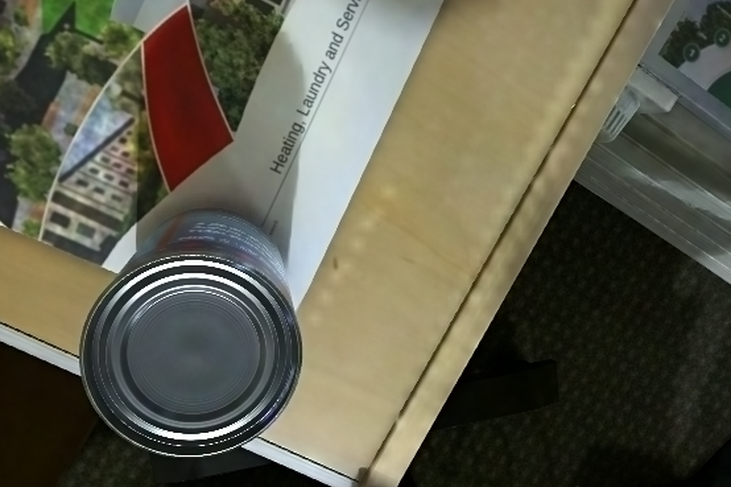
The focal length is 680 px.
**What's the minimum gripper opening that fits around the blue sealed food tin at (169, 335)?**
roughly 7.4 centimetres

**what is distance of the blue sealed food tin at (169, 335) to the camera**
roughly 23.3 centimetres

